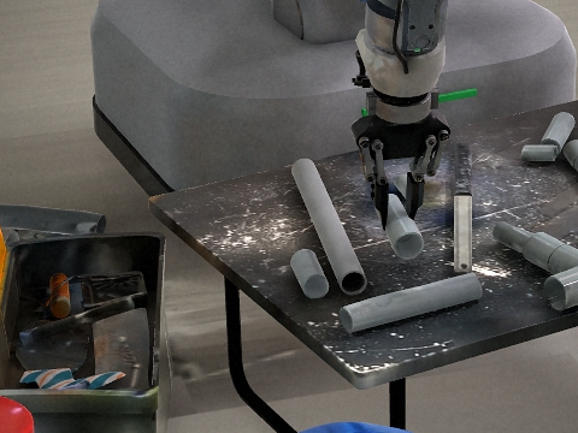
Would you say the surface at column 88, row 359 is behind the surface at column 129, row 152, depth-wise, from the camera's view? nope
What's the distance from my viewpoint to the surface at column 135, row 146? I'd estimate 2.47 m.
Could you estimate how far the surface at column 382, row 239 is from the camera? Depth: 1.88 m.
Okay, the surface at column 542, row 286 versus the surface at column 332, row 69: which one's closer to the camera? The nearer one is the surface at column 542, row 286.
